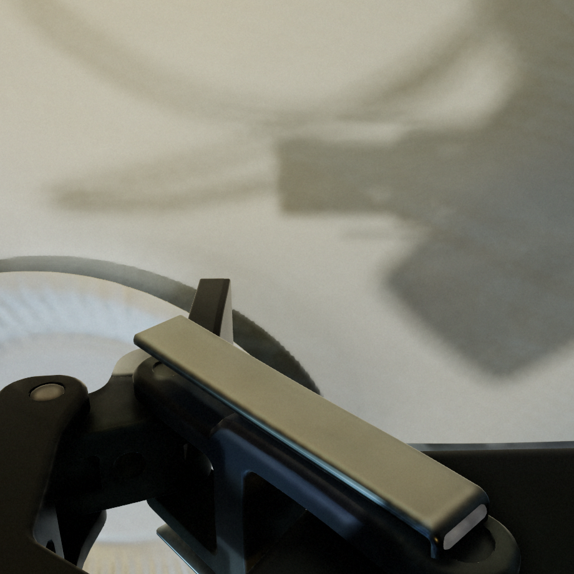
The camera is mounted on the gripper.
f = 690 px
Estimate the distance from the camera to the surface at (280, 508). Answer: roughly 101 millimeters
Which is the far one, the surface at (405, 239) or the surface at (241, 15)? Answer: the surface at (405, 239)
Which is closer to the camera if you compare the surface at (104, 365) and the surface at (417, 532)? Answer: the surface at (417, 532)
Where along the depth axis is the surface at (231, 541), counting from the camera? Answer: roughly 100 millimeters
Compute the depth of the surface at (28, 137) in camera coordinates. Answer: roughly 249 millimeters
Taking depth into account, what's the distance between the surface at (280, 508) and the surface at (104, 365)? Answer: roughly 222 millimeters
